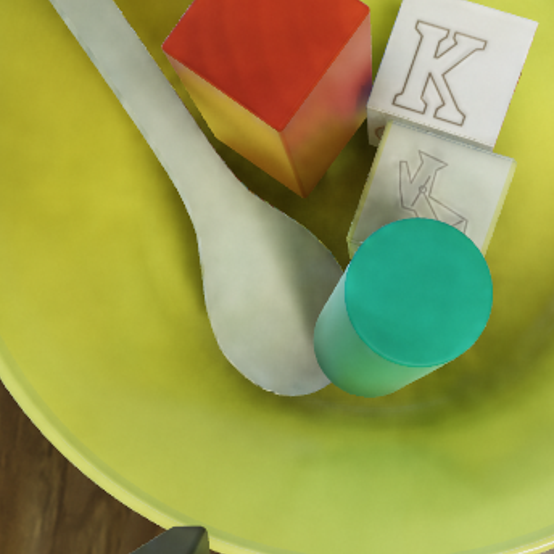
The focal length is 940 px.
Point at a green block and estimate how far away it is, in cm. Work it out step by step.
Location: (388, 314)
Edges: (341, 275), (468, 349)
Apparent size = sqrt((468 - 341)^2 + (349 - 275)^2) = 147 px
Actual size: about 2.7 cm
Depth = focal length * actual size / apparent size = 940 * 2.7 / 147 = 17.3 cm
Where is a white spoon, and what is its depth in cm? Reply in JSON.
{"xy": [256, 250], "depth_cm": 22.5}
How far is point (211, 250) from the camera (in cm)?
21.4
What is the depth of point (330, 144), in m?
0.222
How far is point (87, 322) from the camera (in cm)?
20.8
